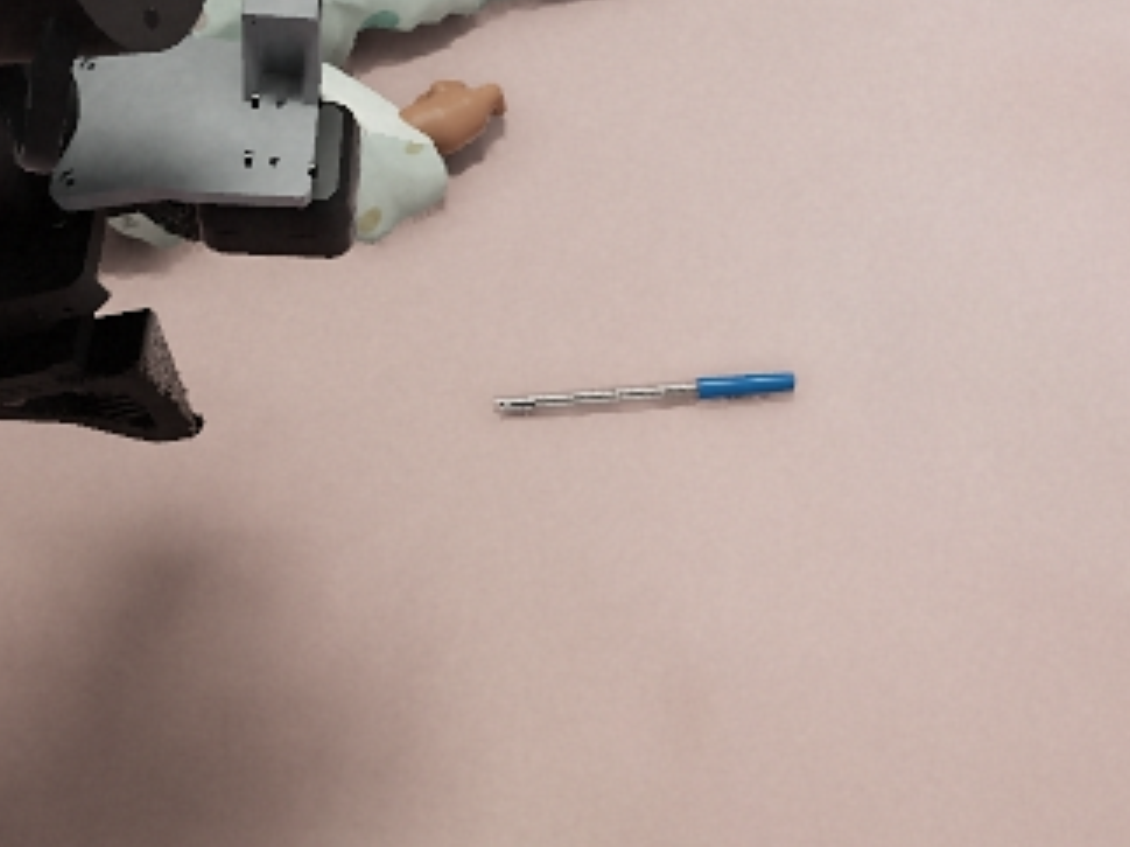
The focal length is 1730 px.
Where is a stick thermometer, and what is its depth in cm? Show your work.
Position in the image: (575, 397)
Opposite edges: (493, 407), (793, 380)
Apparent span = sqrt((793 - 493)^2 + (407 - 380)^2) = 301 px
Actual span: about 12.5 cm
Depth = focal length * actual span / apparent span = 1730 * 12.5 / 301 = 71.8 cm
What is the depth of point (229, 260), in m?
0.74
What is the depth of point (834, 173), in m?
0.80
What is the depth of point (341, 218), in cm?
47.0
